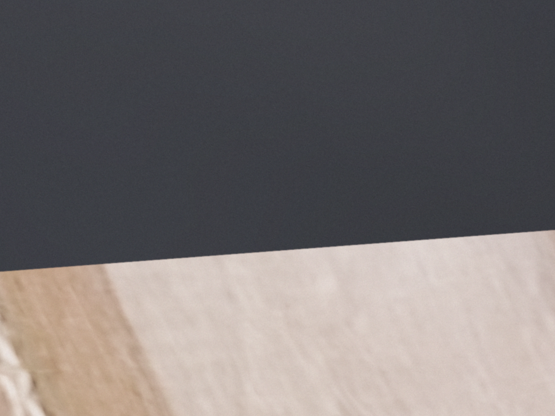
> How far from the camera would you say point (385, 45) is (mm)? Answer in JSON.
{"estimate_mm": 934}
> I want to know how far point (293, 94) is from the camera. Give it in mm. Answer in JSON.
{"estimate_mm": 888}
> How far off is point (332, 137) from whoever took this picture (mm)? Answer in JSON.
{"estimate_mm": 877}
> What's the range from the camera to point (135, 78) (mm)? Answer in JSON.
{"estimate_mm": 859}
> Using depth, how far is point (332, 137) from point (385, 45) (mm)? Answer in JSON.
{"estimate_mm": 72}
